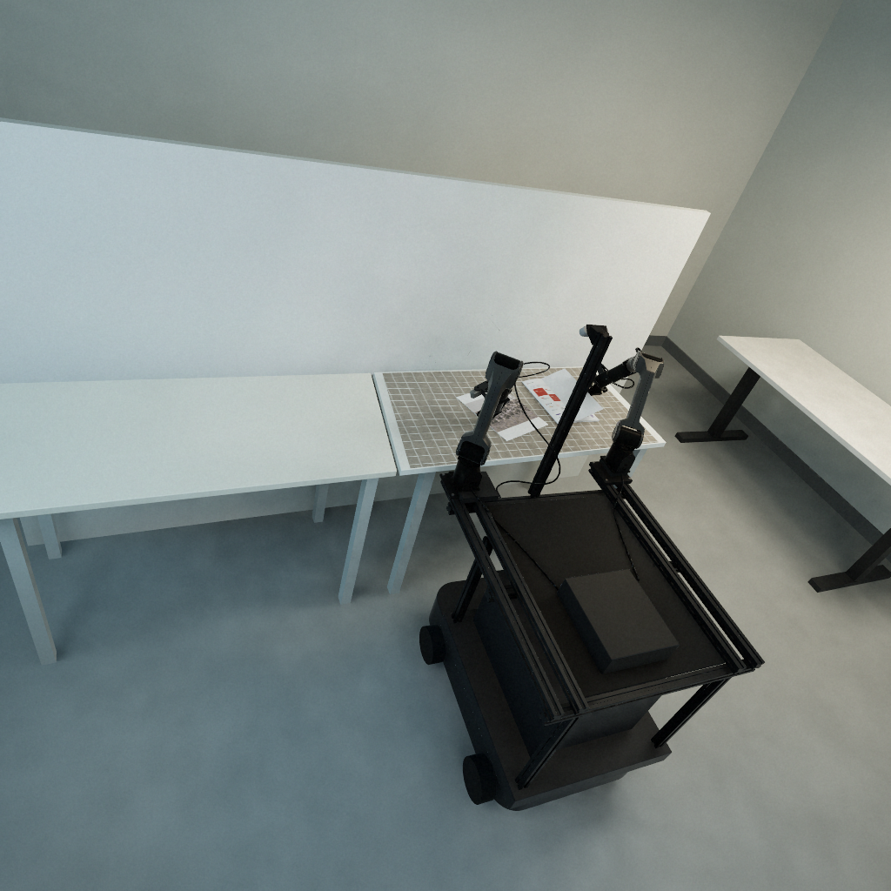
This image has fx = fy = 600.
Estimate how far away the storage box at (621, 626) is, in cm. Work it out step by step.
Actual size ≈ 26.9 cm
Edge pixels: (593, 574), (642, 664)
Apparent size = √((642 - 593)² + (664 - 574)²) = 102 px
Distance from the camera = focal length · actual size / apparent size = 600 · 26.9 / 102 = 158.2 cm
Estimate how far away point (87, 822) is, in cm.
166.1
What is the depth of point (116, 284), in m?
1.77
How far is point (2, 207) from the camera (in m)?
1.54
